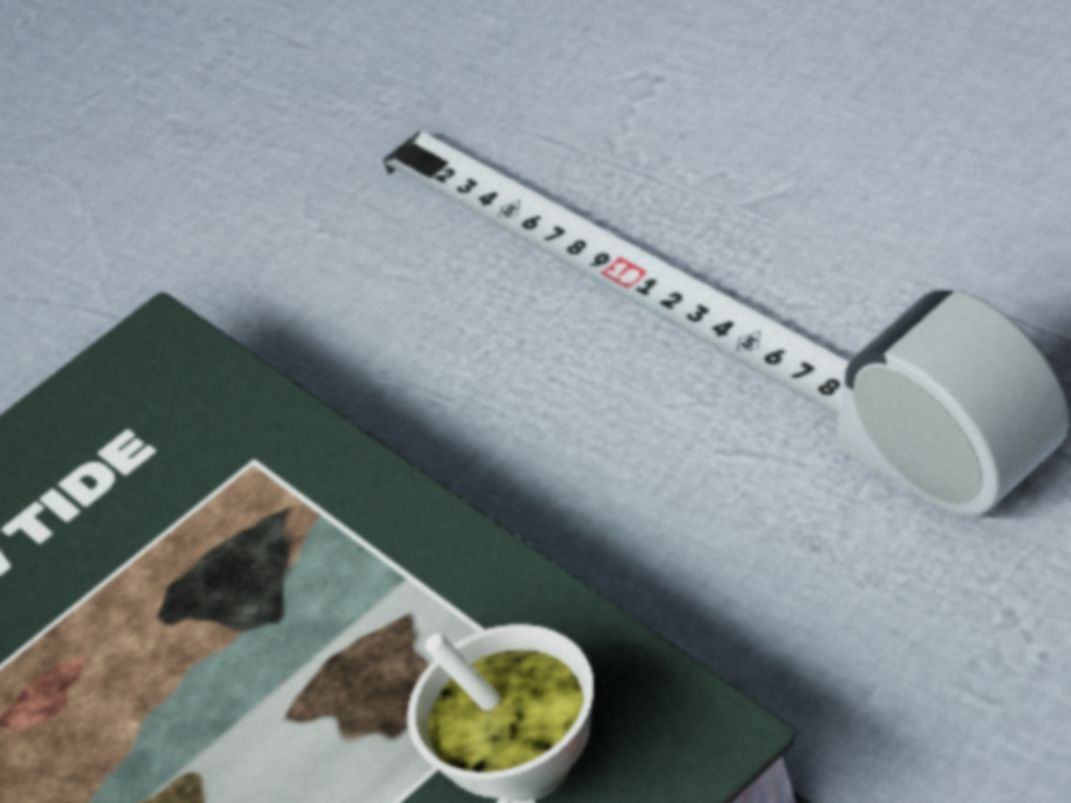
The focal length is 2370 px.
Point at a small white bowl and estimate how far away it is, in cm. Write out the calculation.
Location: (515, 705)
Edges: (408, 713), (590, 713)
Size in pixels = 590 - 408 = 182 px
Physical size: about 4.1 cm
Depth = focal length * physical size / size in pixels = 2370 * 4.1 / 182 = 53.4 cm
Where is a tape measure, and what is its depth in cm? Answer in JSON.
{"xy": [925, 384], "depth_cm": 54.4}
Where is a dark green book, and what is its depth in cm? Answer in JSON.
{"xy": [228, 746], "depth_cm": 54.9}
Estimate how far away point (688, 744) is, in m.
0.52
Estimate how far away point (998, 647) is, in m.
0.55
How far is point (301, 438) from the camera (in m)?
0.61
